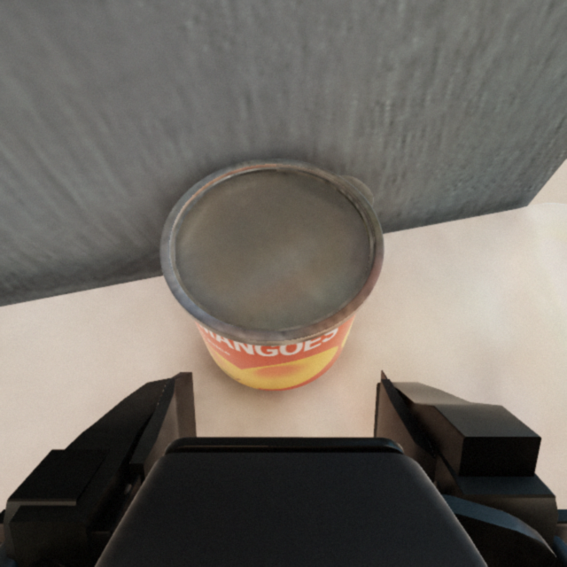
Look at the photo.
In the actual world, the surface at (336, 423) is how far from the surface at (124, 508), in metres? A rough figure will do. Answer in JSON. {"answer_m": 0.09}
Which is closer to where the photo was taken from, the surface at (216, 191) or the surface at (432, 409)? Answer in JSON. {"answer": "surface at (432, 409)"}
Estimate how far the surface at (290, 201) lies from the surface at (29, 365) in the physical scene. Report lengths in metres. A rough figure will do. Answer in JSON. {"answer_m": 0.12}
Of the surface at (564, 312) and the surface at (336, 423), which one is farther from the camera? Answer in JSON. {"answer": "surface at (564, 312)"}
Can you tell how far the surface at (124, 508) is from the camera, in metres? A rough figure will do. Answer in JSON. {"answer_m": 0.07}
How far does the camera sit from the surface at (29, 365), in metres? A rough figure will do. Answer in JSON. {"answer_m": 0.15}
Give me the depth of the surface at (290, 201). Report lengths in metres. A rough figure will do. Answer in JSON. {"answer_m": 0.12}
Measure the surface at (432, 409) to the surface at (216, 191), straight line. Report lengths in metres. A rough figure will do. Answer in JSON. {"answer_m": 0.09}
